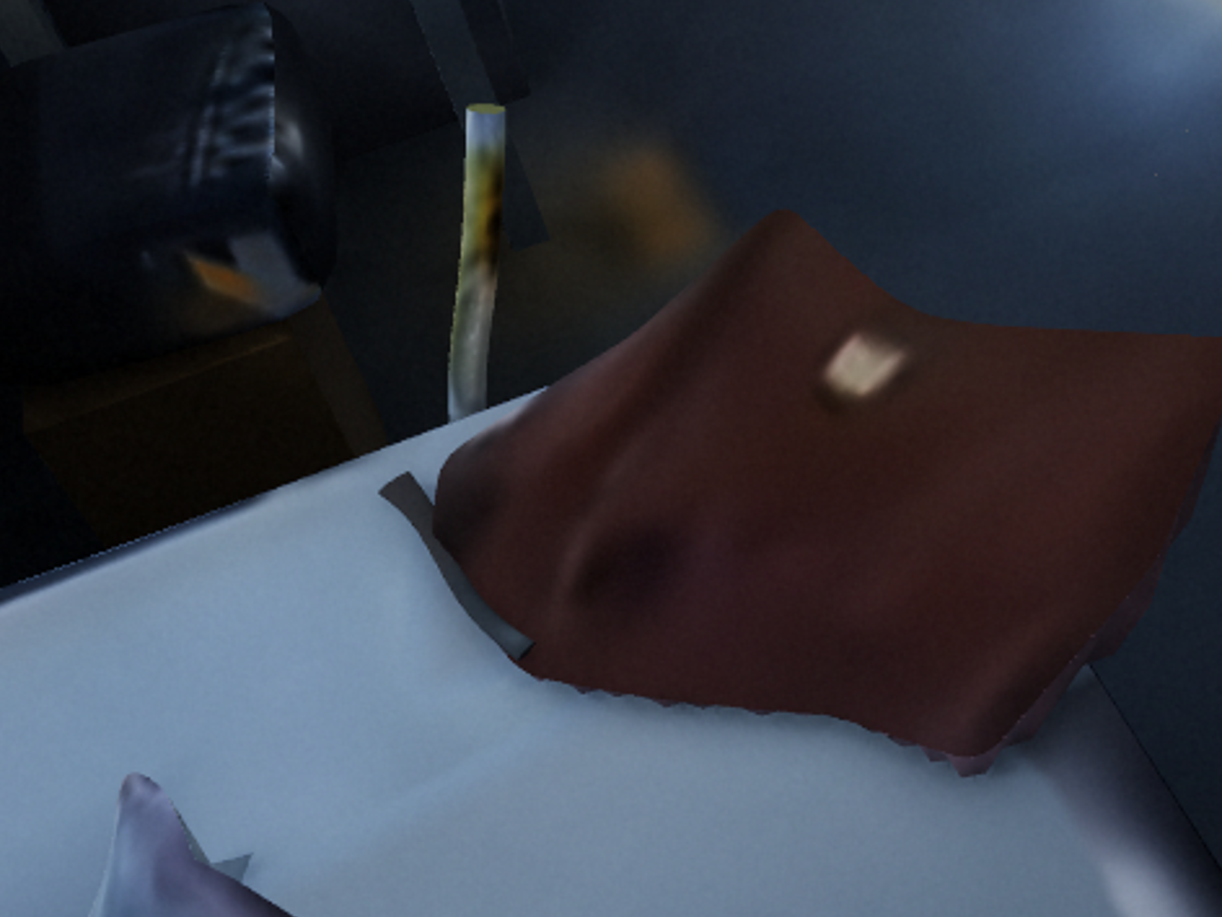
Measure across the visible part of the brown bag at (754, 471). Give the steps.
True span: about 32.3 cm
Endpoints: (520, 404), (1156, 588)
Apparent span = sqrt((1156 - 520)^2 + (588 - 404)^2) = 662 px
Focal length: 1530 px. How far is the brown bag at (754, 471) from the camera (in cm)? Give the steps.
Depth = focal length * true span / apparent span = 1530 * 32.3 / 662 = 74.7 cm
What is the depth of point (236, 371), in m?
1.350
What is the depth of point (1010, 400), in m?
0.688
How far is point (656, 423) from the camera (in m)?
0.740
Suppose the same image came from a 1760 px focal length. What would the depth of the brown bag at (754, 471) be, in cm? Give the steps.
Depth = focal length * true span / apparent span = 1760 * 32.3 / 662 = 85.9 cm
